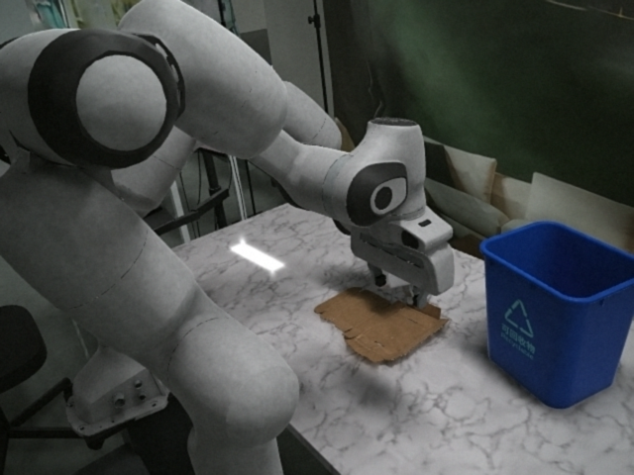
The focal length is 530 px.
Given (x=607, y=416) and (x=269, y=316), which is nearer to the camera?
(x=607, y=416)

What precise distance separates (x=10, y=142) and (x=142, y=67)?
0.146 metres

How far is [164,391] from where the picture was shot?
104.1 centimetres

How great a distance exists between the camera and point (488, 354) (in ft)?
3.446

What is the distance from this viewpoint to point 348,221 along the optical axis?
2.326 feet

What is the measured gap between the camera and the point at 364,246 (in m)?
0.885

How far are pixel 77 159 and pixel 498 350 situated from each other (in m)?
0.860

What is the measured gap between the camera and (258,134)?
53.7cm

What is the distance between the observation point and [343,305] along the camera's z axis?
49.88 inches

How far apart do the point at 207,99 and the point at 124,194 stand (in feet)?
1.519

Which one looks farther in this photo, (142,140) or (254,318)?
(254,318)

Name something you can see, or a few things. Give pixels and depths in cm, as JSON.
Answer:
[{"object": "brown flattened cardboard", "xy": [369, 308], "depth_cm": 124.3}, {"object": "blue recycling bin", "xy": [544, 286], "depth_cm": 82.8}]

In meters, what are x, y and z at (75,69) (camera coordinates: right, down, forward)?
(-0.161, -0.112, 0.352)

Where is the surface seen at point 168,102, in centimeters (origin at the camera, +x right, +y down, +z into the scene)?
(-11.3, -10.3, 40.2)

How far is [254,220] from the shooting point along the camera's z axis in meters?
1.773

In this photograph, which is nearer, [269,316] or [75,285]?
[75,285]

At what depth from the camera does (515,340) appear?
0.951m

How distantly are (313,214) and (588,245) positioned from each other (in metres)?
0.961
